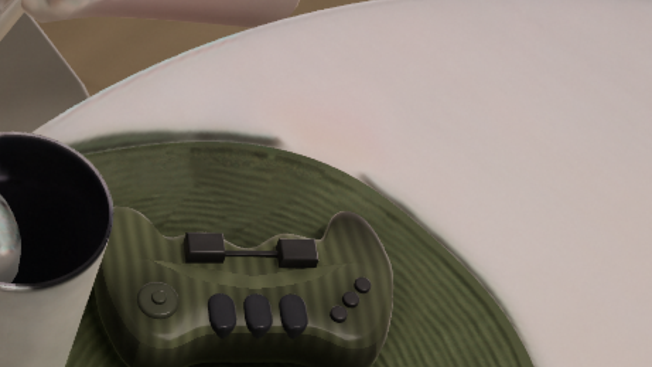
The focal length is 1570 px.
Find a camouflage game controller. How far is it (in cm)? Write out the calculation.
Location: (167, 278)
Edge pixels: (94, 291), (392, 296)
Apparent size = √((392 − 94)² + (296 − 291)²) = 298 px
Actual size ≈ 15.8 cm
Depth = focal length × actual size / apparent size = 1570 × 15.8 / 298 = 83.2 cm
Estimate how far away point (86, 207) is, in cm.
71.5
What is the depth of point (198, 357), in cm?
81.8
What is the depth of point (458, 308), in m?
0.888
